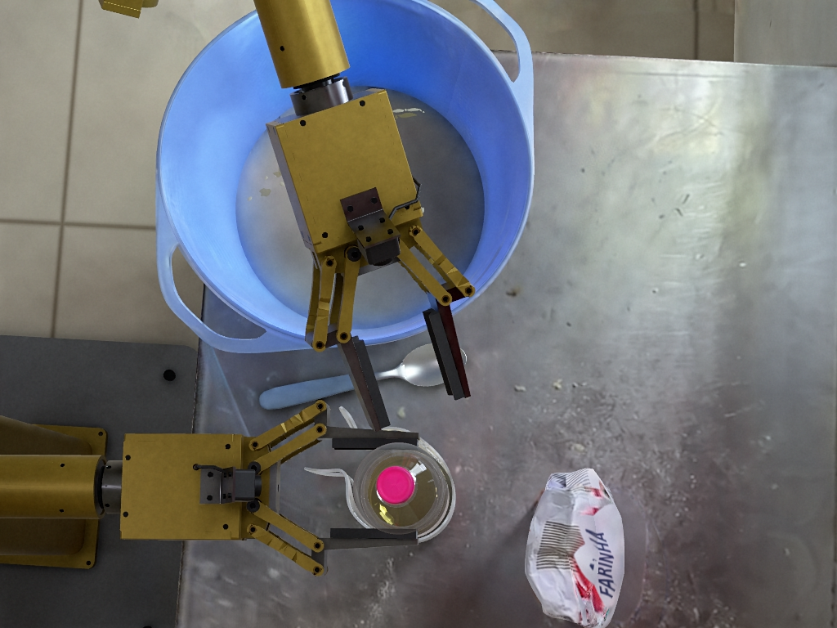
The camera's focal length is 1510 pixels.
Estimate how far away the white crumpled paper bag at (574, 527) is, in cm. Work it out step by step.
Physical size ≈ 12.7 cm
Opposite edges: (574, 472), (574, 623)
Size in the image = 623 - 472 = 151 px
Distance = focal length × physical size / size in the image = 1510 × 12.7 / 151 = 127.0 cm
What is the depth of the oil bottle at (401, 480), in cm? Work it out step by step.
Physical size ≈ 7.0 cm
Opposite edges: (396, 533), (406, 443)
Size in the image = √((406 - 396)² + (533 - 443)²) = 91 px
Distance = focal length × physical size / size in the image = 1510 × 7.0 / 91 = 116.2 cm
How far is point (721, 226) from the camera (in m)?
1.41
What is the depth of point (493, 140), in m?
1.34
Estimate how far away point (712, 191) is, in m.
1.42
